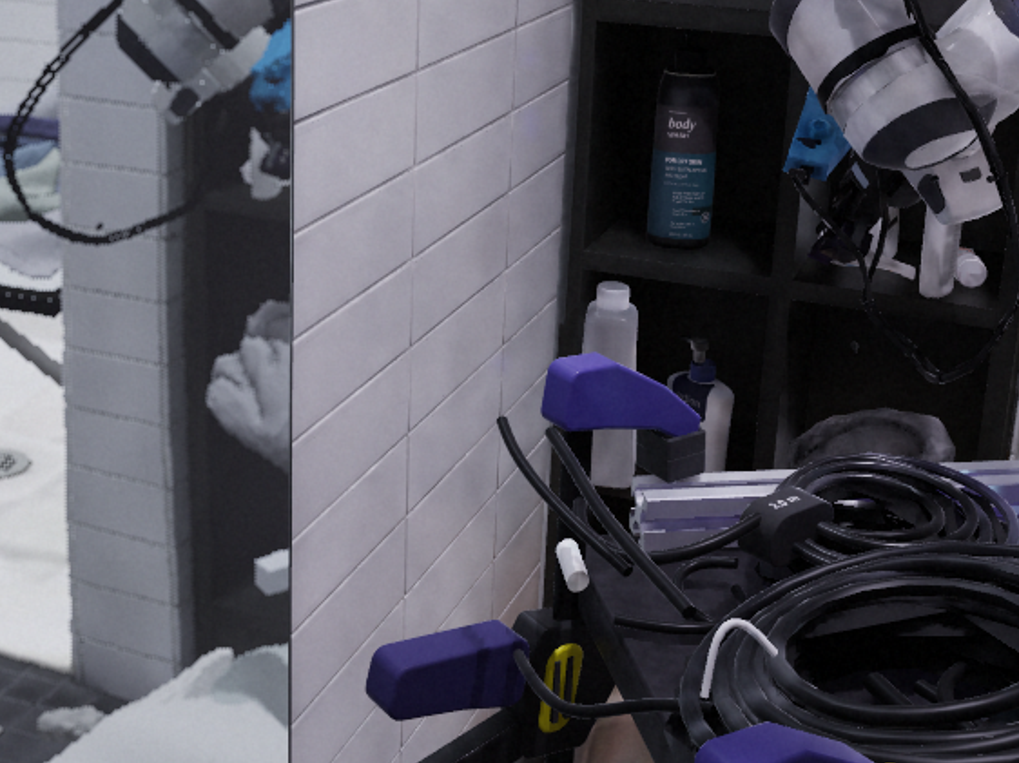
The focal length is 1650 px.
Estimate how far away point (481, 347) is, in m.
1.473
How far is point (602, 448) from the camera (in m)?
1.660
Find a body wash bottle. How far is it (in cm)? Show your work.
Location: (684, 193)
Edge pixels: (677, 247), (691, 72)
Span in pixels = √((691 - 677)² + (247 - 72)²) = 176 px
Real span ≈ 17.6 cm
Depth = focal length × real span / span in pixels = 1650 × 17.6 / 176 = 165.0 cm
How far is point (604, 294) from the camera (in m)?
1.625
